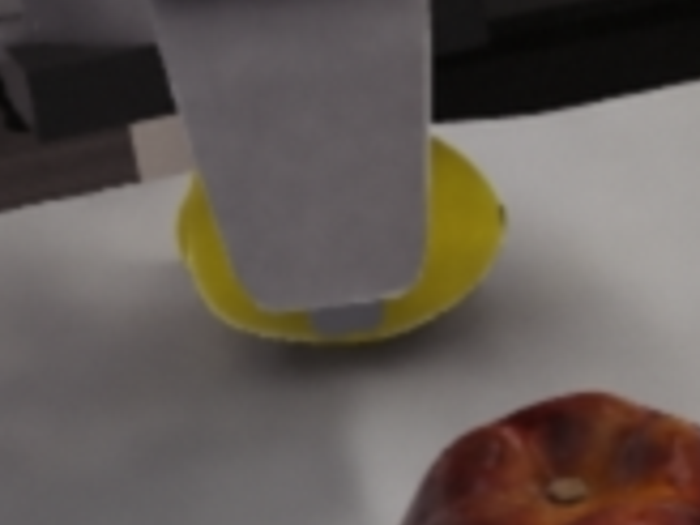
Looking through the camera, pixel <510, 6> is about 697 mm away.
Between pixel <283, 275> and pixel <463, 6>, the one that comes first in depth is pixel <283, 275>.
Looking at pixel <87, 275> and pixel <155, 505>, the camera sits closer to pixel <155, 505>.
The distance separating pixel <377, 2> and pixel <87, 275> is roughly 242 mm.
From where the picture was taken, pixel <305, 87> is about 309 mm away.
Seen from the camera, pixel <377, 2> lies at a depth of 306 mm.
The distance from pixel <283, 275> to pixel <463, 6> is 320 mm.
